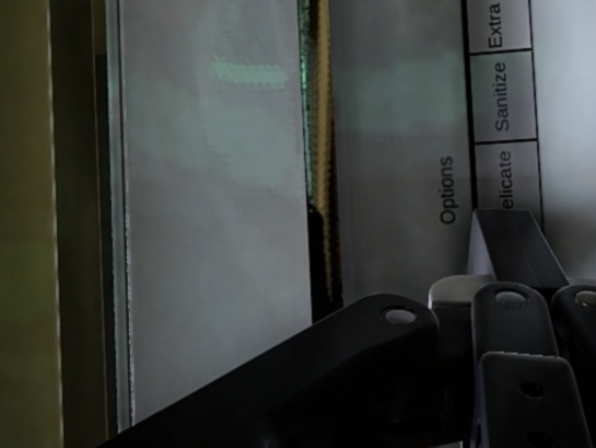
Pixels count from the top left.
How much do the fingers need to go left or right to get in line with the point at <44, 24>?
Answer: 94 mm left
Forward distance along the gripper's pointing direction, fingertips to the point at <44, 24>?
Answer: approx. 13 mm
